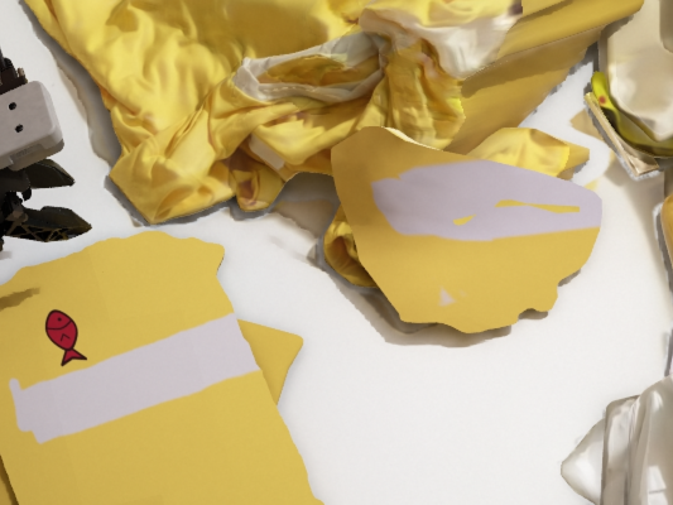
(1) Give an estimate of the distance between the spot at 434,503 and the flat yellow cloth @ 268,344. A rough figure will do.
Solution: My estimate is 0.2m.
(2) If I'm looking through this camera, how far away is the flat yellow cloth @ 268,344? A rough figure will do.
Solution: Its depth is about 1.3m.
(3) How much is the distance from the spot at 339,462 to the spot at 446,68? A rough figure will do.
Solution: Estimated: 0.3m.
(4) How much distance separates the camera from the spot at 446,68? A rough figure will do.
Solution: It's roughly 1.3m from the lens.
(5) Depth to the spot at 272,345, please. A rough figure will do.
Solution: That's 1.3m.
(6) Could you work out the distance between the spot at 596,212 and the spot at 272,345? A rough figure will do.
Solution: Close to 0.3m.
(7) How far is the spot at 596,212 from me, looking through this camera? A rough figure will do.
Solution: Estimated at 1.4m.
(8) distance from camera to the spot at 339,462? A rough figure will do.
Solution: The spot at 339,462 sits about 1.2m away.
